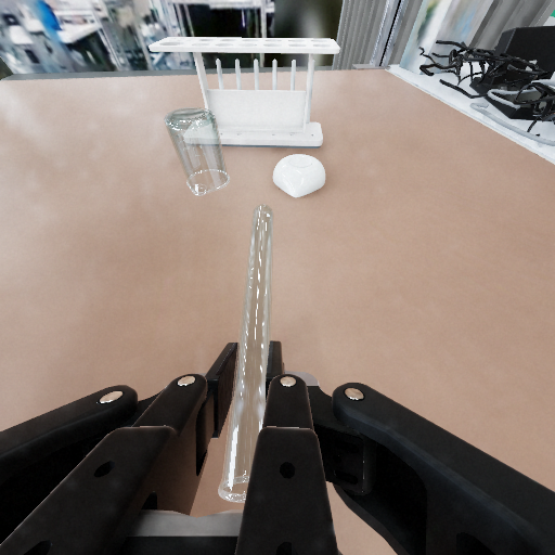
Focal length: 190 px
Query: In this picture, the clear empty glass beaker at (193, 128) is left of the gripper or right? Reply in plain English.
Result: Left for the clear empty glass beaker.
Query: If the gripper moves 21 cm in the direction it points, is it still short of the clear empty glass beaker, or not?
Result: Nope.
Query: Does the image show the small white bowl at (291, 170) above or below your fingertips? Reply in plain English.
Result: In the image, the small white bowl at (291, 170) is above the fingertips.
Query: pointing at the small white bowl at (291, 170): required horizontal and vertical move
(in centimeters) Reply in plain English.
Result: I'd say 2.8 cm to the right and 16.5 cm up.
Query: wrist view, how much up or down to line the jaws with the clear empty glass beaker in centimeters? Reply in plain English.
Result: That's 18.3 cm up, gripper frame.
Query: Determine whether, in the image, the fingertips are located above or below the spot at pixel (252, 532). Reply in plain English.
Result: In the image, the fingertips are above the spot at pixel (252, 532).
